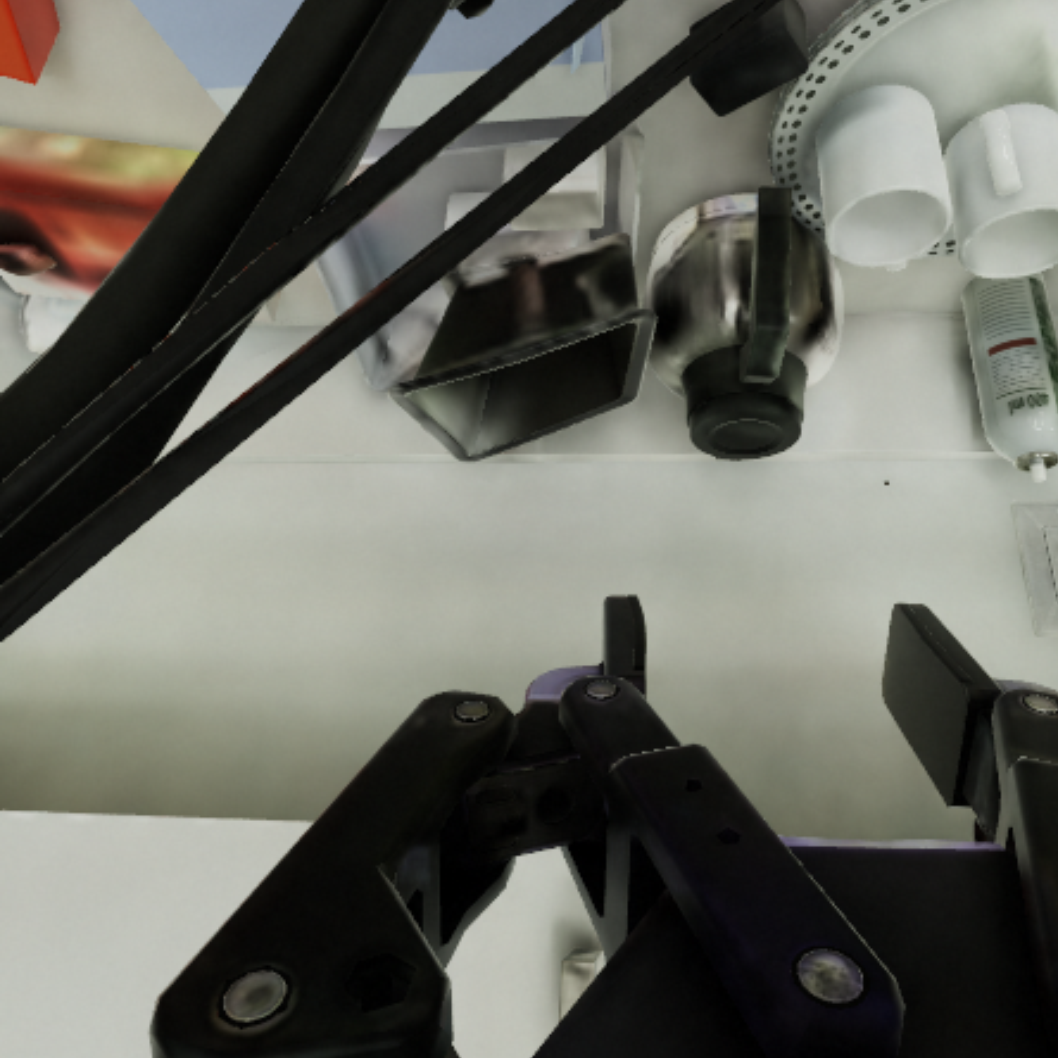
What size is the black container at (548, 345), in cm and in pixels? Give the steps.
Actual size ≈ 19.9 cm
Opposite edges: (389, 399), (653, 311)
Apparent size = √((653 − 389)² + (399 − 311)²) = 278 px
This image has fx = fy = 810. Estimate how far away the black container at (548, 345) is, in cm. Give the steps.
Depth = focal length × actual size ÷ apparent size = 810 × 19.9 ÷ 278 = 58.0 cm
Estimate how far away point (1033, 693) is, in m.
0.123
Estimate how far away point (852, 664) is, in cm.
67.9
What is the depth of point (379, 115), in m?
0.070
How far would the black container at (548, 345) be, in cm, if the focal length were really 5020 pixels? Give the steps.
Depth = focal length × actual size ÷ apparent size = 5020 × 19.9 ÷ 278 = 359.3 cm
